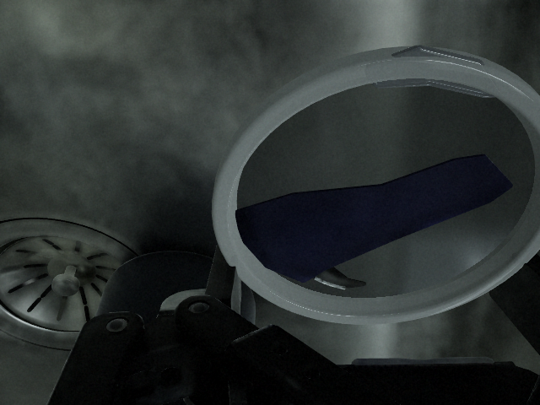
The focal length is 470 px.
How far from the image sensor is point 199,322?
108 mm

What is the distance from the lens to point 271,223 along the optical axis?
0.447 ft

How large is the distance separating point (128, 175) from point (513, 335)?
0.246 m

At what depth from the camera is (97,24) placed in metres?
0.181

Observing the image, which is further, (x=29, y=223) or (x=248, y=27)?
(x=29, y=223)

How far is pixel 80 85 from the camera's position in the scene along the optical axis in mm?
197

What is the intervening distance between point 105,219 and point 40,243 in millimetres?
54

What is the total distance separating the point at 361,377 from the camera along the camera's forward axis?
94mm

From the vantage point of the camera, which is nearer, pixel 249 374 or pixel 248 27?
pixel 249 374

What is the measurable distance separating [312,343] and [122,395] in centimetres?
21.8

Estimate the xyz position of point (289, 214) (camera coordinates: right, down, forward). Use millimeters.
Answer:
(6, 3, 134)

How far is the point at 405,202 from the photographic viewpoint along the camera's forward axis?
13.1 centimetres

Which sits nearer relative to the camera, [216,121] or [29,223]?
[216,121]

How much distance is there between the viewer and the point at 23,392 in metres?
0.340

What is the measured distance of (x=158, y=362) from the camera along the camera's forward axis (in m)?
0.110

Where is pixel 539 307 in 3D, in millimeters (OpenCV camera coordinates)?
(75, 29, 133)

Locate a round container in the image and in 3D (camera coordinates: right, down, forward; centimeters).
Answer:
(341, 194), at (1.9, -0.2, 12.9)

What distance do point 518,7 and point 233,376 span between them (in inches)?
6.77
